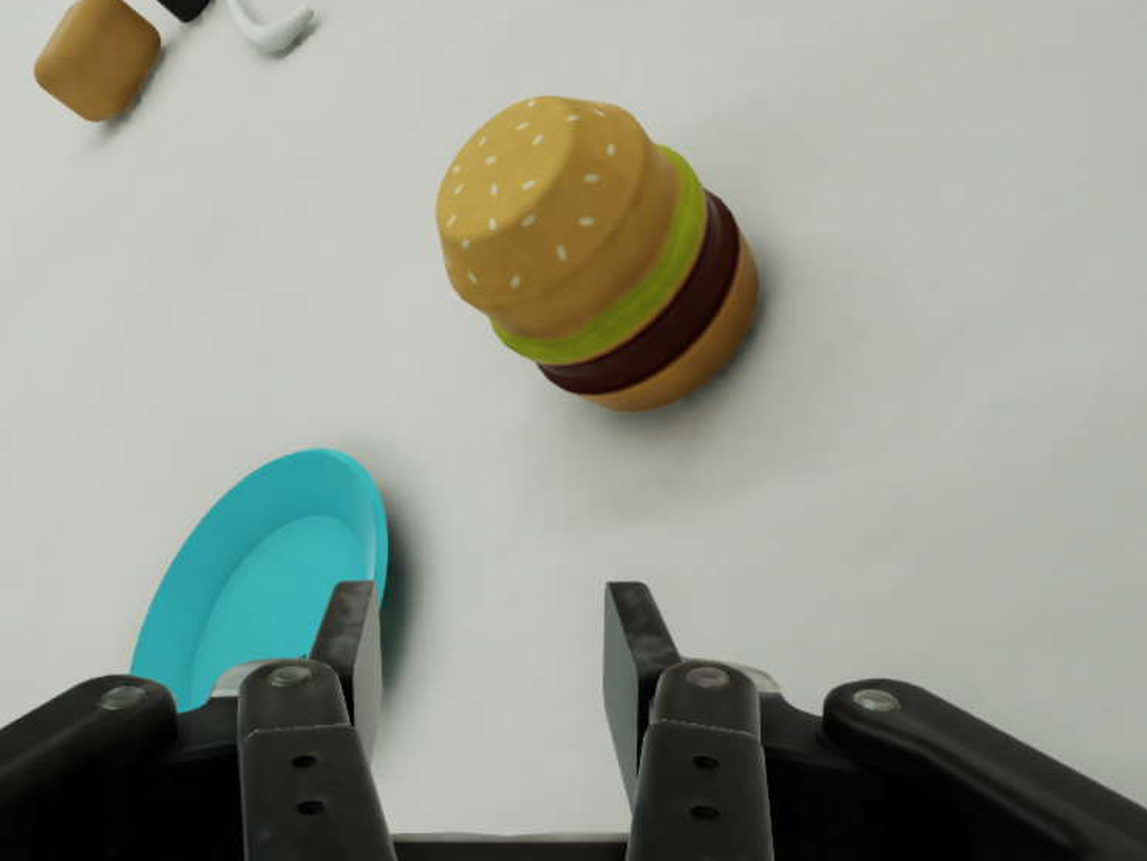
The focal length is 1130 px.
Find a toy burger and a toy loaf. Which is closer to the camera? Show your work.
Toy burger: pixel (572, 224), depth ~ 20.7 cm
Toy loaf: pixel (99, 82), depth ~ 59.9 cm
Compare the depths: 20.7 < 59.9
Closer to the camera: toy burger
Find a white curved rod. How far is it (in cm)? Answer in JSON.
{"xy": [283, 36], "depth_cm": 49.6}
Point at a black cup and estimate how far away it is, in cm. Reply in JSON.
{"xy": [189, 0], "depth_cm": 61.2}
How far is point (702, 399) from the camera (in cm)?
23.7
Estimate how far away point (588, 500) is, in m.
0.24
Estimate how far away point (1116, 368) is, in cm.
18.2
